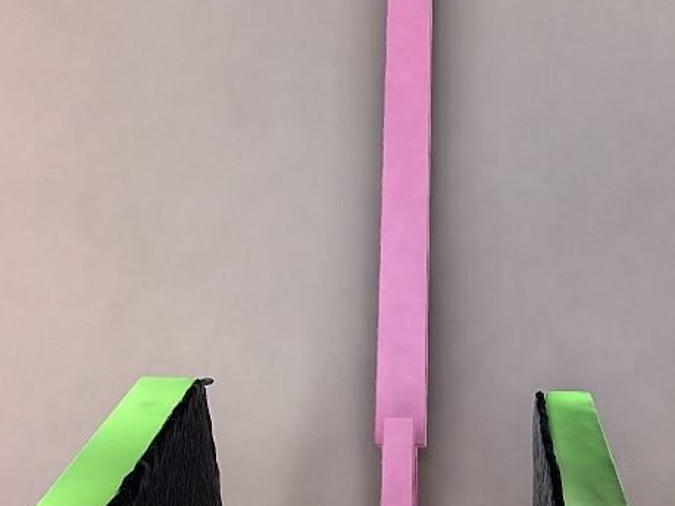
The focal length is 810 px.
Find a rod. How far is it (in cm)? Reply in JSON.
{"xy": [397, 161], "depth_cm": 17.5}
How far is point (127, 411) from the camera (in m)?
0.093
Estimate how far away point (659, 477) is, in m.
0.172
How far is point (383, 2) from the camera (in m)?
0.198
